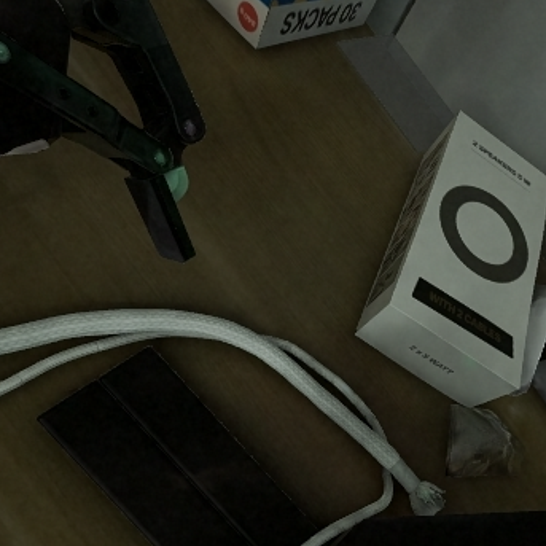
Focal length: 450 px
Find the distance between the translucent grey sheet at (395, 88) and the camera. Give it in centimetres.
about 49.1 centimeters
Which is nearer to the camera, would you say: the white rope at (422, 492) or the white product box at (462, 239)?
the white rope
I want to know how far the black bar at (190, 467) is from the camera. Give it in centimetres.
about 23.7 centimeters
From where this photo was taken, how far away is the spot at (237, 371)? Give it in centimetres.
about 28.8 centimeters
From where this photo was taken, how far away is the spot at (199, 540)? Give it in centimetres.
about 22.0 centimeters
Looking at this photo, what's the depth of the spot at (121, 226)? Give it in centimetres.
about 31.6 centimeters
